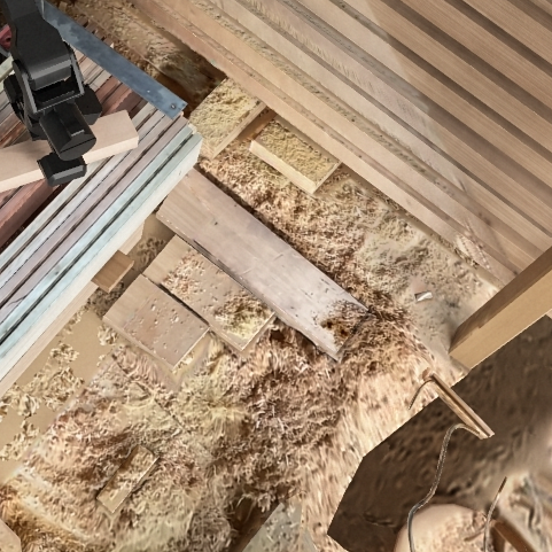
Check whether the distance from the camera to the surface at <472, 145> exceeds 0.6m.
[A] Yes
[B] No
A
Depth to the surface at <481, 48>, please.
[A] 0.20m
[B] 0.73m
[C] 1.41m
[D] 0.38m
C
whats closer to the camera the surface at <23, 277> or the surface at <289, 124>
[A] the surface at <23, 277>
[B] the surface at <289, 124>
A
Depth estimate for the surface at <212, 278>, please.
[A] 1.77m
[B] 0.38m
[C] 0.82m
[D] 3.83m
A
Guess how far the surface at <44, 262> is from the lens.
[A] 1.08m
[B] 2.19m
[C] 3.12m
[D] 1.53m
D
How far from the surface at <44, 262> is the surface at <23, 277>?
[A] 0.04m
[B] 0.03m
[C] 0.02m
A
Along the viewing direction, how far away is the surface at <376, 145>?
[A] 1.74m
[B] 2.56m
A
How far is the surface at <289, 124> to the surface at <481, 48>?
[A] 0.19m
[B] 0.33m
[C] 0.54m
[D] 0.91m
C
